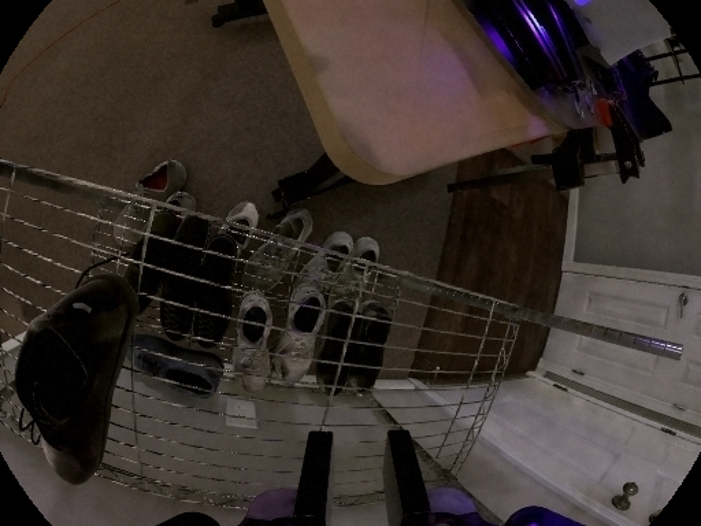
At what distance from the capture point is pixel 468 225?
111.6 centimetres

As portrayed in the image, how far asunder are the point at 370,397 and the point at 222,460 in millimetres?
503

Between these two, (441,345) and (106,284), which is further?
(441,345)

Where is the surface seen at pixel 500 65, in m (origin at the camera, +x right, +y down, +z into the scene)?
(0.099, -0.131, 0.129)

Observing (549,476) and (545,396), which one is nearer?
(549,476)

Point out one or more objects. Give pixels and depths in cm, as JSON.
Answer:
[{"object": "wire shoe rack", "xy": [482, 510], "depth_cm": 31.6}, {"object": "dark sneaker", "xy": [81, 358], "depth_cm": 12.6}]

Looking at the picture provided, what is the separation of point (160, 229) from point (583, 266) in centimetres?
209.1

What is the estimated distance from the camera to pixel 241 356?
1.983 feet

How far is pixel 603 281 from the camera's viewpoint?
3.875 ft

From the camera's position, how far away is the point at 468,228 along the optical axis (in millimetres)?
1117

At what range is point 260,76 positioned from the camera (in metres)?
0.75

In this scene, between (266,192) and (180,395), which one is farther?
(266,192)

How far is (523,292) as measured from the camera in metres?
1.31

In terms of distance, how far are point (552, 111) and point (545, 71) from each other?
41mm

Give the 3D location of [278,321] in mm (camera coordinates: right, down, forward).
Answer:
(-232, 188, 851)

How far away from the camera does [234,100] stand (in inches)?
28.89

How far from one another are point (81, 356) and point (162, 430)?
0.43 m

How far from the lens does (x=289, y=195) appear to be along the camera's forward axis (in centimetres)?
77.1
